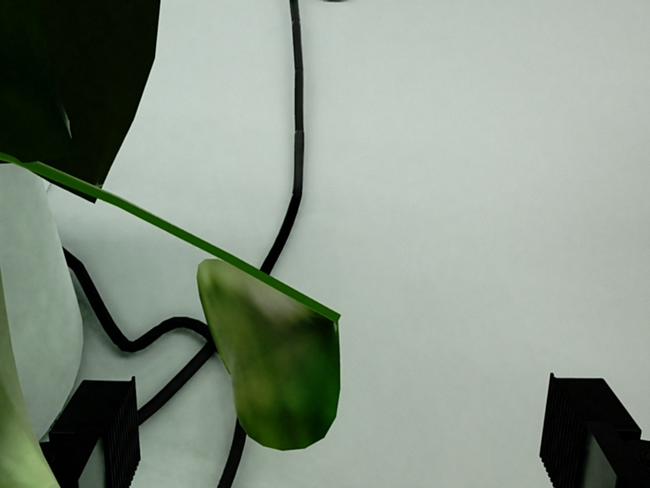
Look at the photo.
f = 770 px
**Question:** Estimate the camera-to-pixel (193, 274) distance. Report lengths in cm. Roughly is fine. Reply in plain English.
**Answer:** Close to 30 cm.

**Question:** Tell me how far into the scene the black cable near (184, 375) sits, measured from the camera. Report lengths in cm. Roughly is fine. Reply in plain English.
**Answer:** 27 cm or so.

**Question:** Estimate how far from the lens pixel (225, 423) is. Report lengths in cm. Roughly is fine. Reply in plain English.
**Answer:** Somewhere near 26 cm.

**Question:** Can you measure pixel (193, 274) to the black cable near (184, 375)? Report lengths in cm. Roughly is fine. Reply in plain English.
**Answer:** 5 cm or so.

